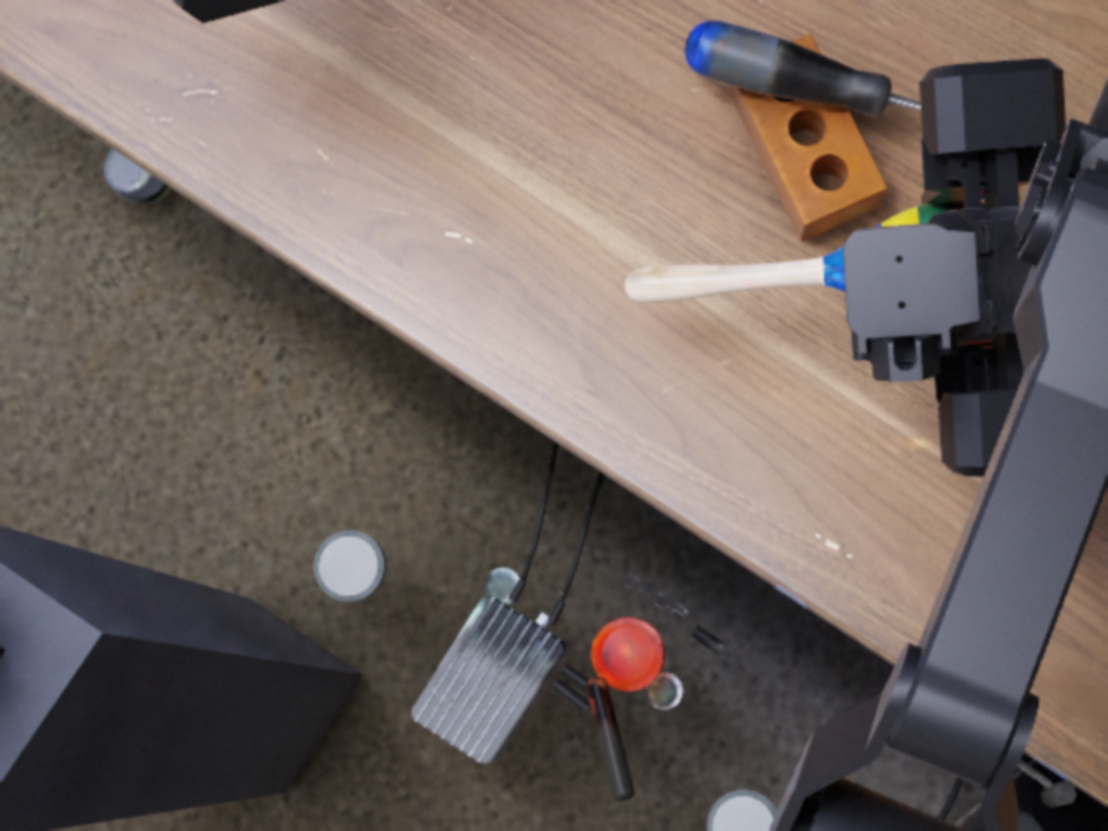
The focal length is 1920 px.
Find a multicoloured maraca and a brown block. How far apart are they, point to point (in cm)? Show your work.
Multicoloured maraca: pixel (672, 283), depth ≈ 96.9 cm
Brown block: pixel (800, 163), depth ≈ 105.4 cm
Difference across the image ≈ 10.4 cm
Depth difference = 105.4 − 96.9 = 8.5 cm
Distance = √(difference across the image² + depth difference²) = √(10.4² + 8.5²) = 13.4 cm
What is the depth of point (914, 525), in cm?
105.6
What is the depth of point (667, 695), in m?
1.59
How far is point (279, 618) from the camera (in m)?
1.94
